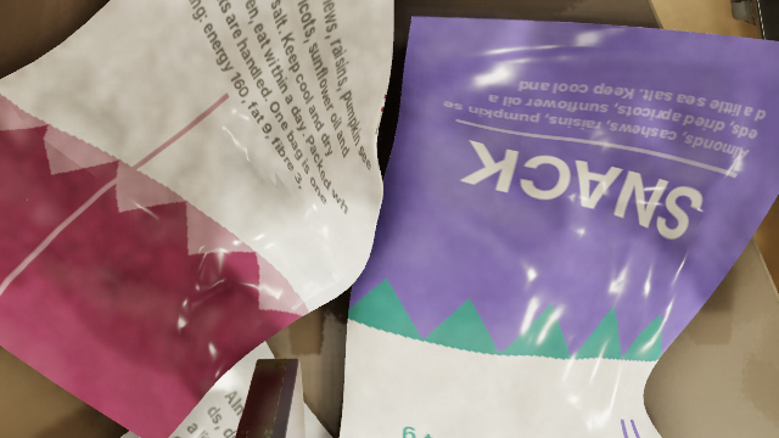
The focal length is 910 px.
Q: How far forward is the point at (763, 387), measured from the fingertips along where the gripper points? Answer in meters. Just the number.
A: 0.009
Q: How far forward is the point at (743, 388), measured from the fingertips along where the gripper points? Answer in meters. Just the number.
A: 0.009
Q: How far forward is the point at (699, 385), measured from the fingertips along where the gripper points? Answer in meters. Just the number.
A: 0.009
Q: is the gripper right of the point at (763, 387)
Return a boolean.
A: False
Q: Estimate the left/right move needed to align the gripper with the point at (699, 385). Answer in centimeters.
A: right 3.5
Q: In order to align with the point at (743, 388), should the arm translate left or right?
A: right
